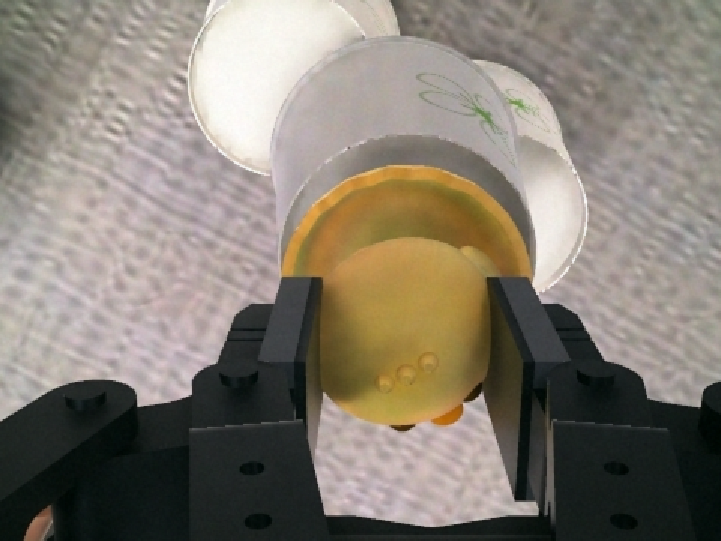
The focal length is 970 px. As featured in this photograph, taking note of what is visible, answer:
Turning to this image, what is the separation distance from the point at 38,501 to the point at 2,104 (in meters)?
0.280

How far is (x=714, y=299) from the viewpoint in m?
0.379

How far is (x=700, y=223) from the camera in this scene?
368 mm

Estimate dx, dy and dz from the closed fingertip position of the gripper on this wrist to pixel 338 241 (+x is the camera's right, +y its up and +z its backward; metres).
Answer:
(-0.012, 0.018, -0.028)

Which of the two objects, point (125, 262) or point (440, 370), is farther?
point (125, 262)

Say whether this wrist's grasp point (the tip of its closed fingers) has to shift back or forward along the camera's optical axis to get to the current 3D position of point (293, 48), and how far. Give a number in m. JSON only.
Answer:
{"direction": "forward", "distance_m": 0.104}

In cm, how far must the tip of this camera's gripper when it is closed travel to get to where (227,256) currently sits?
21.7

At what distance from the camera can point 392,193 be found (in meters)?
0.187

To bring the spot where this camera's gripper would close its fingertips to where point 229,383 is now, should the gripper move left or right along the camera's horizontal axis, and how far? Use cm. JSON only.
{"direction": "left", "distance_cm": 2.4}

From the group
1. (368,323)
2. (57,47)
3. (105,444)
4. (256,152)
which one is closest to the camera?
(105,444)

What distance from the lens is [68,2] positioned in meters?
0.341

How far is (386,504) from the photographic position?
0.409 metres

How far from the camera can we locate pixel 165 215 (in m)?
0.367

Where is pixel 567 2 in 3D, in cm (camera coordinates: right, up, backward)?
(7.2, 9.4, -34.0)

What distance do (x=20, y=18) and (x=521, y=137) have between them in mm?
186

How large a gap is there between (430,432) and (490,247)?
220mm

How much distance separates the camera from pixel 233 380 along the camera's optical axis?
122 mm

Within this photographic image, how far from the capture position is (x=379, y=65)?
0.785 ft

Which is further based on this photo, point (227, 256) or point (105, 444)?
point (227, 256)

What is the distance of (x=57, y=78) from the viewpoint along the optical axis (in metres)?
0.350

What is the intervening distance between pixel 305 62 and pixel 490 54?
0.329ft

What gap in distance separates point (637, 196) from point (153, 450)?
0.283 m

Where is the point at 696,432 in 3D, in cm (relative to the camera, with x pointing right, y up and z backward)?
(4.2, -2.0, -12.1)

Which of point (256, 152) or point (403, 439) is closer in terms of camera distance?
point (256, 152)

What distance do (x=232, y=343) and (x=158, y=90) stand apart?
8.83 inches

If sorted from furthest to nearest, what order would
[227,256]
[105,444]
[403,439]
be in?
[403,439] → [227,256] → [105,444]

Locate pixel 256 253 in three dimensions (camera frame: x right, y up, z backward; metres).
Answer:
(-0.040, 0.007, -0.372)
